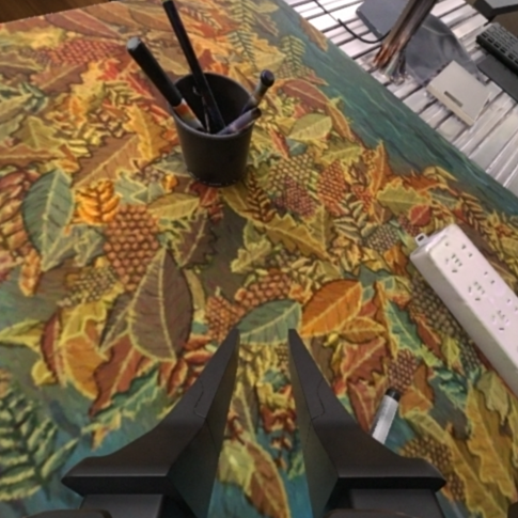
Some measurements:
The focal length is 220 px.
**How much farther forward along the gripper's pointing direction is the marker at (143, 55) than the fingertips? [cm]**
13.0 cm

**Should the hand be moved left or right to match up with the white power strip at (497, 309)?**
right

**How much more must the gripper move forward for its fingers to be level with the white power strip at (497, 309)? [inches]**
4.5 in

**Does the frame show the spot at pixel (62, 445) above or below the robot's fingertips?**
below

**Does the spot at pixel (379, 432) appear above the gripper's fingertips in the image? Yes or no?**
no

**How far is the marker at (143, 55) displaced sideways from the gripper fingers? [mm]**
left 89 mm

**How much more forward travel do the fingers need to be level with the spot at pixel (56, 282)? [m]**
0.081 m

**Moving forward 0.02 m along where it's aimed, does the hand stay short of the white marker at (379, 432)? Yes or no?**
no

